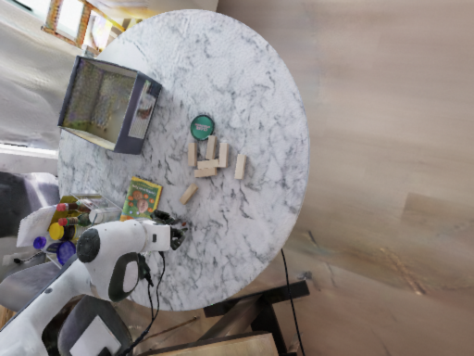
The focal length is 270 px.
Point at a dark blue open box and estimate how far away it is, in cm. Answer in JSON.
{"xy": [99, 92], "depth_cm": 108.7}
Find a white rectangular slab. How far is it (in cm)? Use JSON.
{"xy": [86, 345], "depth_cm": 142.4}
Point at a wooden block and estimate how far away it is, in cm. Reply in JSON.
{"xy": [225, 150], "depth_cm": 85.0}
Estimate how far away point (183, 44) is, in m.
0.947
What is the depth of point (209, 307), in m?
1.564
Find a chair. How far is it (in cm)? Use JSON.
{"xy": [64, 346], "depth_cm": 149.4}
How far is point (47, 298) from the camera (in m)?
0.574
